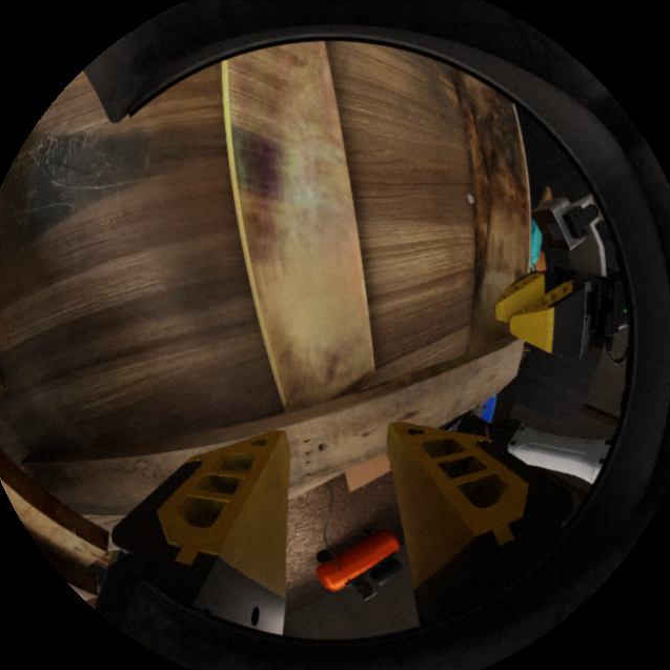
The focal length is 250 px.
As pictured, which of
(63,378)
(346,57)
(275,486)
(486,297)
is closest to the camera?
(275,486)

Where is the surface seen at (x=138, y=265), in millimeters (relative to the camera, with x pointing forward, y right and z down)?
(145, -149, -52)

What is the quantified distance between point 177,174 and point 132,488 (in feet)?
0.87

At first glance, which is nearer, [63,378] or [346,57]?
[63,378]

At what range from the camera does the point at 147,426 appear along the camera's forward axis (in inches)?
6.89

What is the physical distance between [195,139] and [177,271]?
4.38 inches

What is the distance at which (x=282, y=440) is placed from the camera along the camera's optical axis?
83mm

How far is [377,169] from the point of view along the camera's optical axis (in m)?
0.23

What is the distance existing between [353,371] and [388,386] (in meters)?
0.04

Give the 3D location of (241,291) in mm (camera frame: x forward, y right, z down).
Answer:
(197, -77, -36)

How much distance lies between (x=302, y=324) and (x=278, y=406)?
93 mm

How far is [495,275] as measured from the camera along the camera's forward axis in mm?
334

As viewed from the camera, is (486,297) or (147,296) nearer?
(147,296)

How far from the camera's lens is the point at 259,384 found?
227 mm

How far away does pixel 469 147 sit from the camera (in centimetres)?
29.4

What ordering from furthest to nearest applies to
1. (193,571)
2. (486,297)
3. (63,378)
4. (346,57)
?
(486,297), (346,57), (63,378), (193,571)

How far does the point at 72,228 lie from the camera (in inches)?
4.06

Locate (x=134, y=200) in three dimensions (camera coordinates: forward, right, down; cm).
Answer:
(12.8, -15.1, -10.1)

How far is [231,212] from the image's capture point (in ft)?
0.57

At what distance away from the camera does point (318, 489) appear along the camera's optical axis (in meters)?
1.41

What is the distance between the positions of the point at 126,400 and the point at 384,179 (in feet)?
1.10

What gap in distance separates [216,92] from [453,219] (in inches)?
13.29
